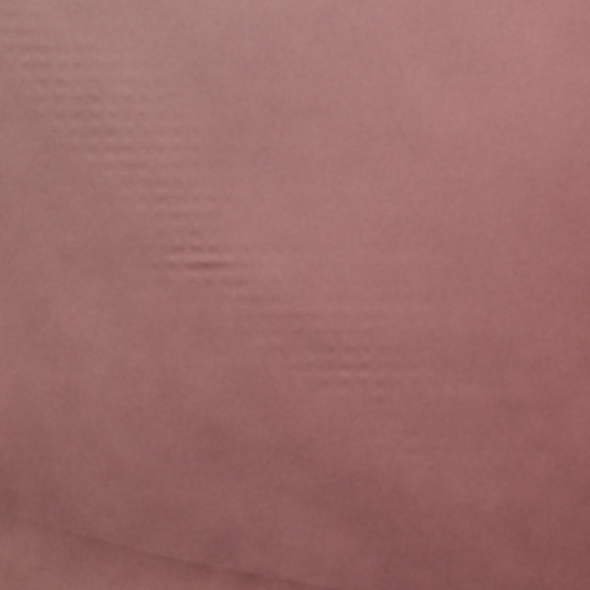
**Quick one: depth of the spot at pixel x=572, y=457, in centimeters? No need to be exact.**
9 centimeters

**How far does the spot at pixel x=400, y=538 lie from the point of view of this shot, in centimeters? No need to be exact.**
10 centimeters

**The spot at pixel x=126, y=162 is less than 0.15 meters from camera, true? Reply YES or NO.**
YES

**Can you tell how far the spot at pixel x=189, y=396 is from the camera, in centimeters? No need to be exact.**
10 centimeters

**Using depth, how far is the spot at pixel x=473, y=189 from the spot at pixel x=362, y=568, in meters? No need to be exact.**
0.03 meters

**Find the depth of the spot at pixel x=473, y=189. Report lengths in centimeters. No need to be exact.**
8 centimeters

